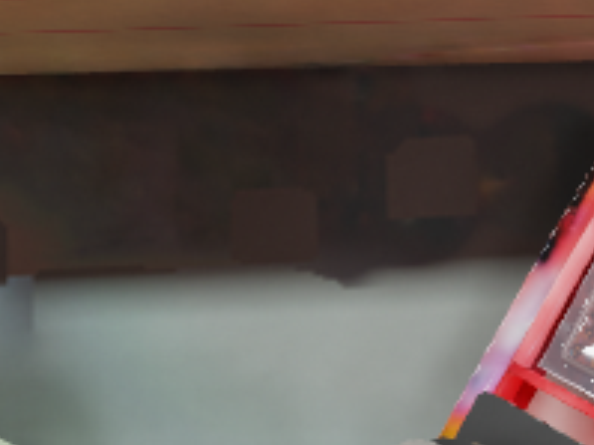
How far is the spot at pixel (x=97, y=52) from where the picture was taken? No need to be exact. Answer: 132 cm
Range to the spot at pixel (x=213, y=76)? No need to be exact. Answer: 138 cm
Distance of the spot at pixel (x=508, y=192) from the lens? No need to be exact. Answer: 132 cm
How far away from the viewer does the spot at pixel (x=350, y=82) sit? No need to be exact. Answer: 135 cm
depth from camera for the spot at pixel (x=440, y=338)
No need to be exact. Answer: 132 cm
